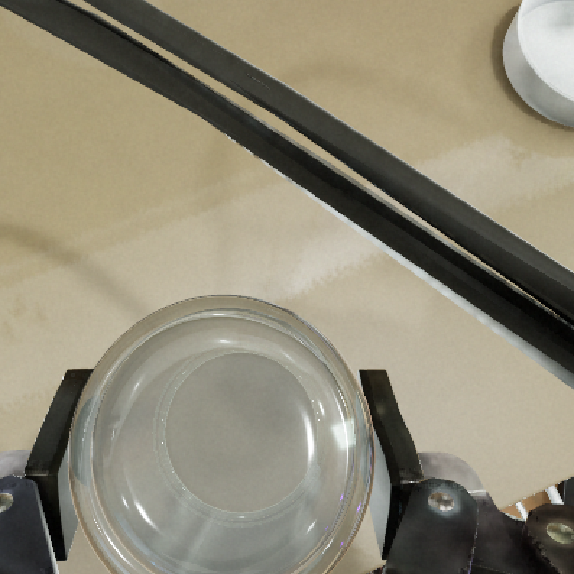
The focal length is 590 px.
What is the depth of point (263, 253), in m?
0.260
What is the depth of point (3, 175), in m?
0.271
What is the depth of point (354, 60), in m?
0.289
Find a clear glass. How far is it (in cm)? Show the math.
Pixel: (275, 463)
Edges: (69, 436), (374, 436)
Span in the image = 374 − 69 = 305 px
Physical span ≈ 5.8 cm
Distance = focal length × physical span / span in the image = 590 × 5.8 / 305 = 11.2 cm
